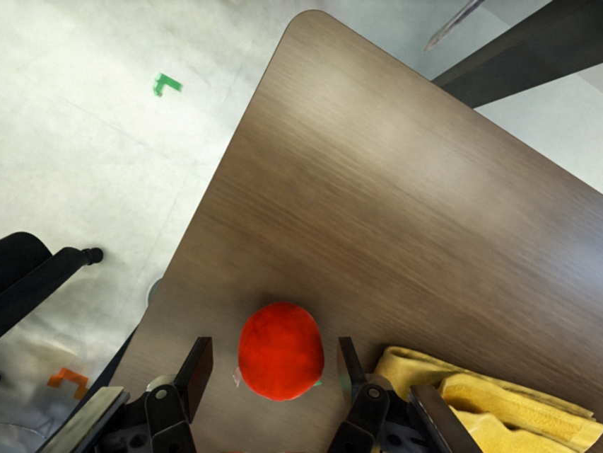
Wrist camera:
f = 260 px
Is the surface at (x=388, y=178) more distant from the camera than 10 cm? -> Yes.
please estimate depth for the surface at (x=307, y=117)
(Unit: centimetres) No need to be exact. -> 15 cm.
the surface at (x=27, y=37) vs the red plushie seen at (x=268, y=356), which is further away -> The surface at (x=27, y=37).
How far back from the lens is the surface at (x=182, y=284) in centimetres? No need to be exact. -> 17 cm.
Check: the surface at (x=326, y=17) nearer than 20 cm to camera? -> Yes.
need distance the red plushie seen at (x=268, y=356) to the surface at (x=182, y=284)
(Unit: centimetres) No need to be exact. -> 8 cm.
Say the depth of the surface at (x=530, y=114). (Unit: centimetres) No need to be exact. -> 85 cm.
Checking: how far is the surface at (x=113, y=42) from my camera right now in centimetres? No need to be exact. -> 76 cm.
